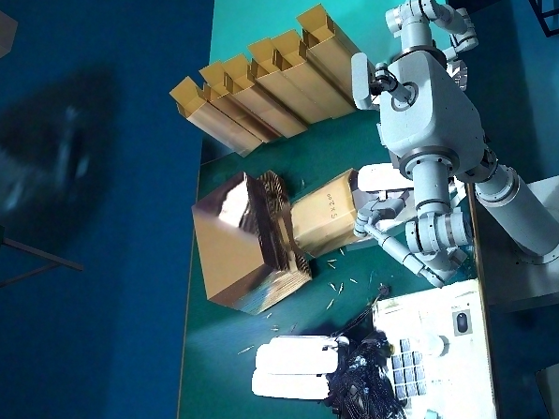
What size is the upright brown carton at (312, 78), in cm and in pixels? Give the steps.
Physical size ≈ 48.6 cm
Endpoints: (275, 36), (346, 115)
Size in the image = sqrt((346 - 275)^2 + (115 - 36)^2) = 106 px
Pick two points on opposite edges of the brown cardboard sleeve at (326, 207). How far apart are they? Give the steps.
Physical size ≈ 26.0 cm
Endpoints: (318, 187), (343, 245)
Size in the image = sqrt((343 - 318)^2 + (245 - 187)^2) = 63 px
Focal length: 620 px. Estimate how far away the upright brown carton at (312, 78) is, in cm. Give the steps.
Distance = focal length * physical size / size in the image = 620 * 48.6 / 106 = 284.3 cm
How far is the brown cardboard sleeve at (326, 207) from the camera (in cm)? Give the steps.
Distance = focal length * physical size / size in the image = 620 * 26.0 / 63 = 255.9 cm
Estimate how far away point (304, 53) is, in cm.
252.5
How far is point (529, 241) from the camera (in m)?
2.40
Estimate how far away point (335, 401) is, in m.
2.26
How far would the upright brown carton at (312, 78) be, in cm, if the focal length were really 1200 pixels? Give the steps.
Distance = focal length * physical size / size in the image = 1200 * 48.6 / 106 = 550.2 cm
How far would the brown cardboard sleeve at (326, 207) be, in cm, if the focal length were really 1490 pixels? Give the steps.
Distance = focal length * physical size / size in the image = 1490 * 26.0 / 63 = 614.9 cm
